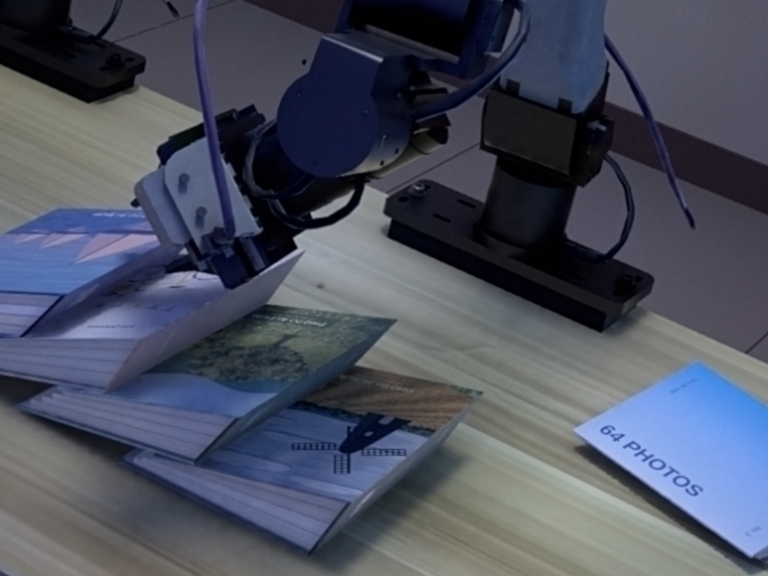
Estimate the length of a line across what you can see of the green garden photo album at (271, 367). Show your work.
Actual size ≈ 20.4 cm
Edges: (98, 434), (397, 320)
Apparent size = √((397 − 98)² + (434 − 320)²) = 320 px
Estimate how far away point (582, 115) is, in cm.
155.3
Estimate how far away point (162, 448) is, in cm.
130.1
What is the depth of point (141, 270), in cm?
143.3
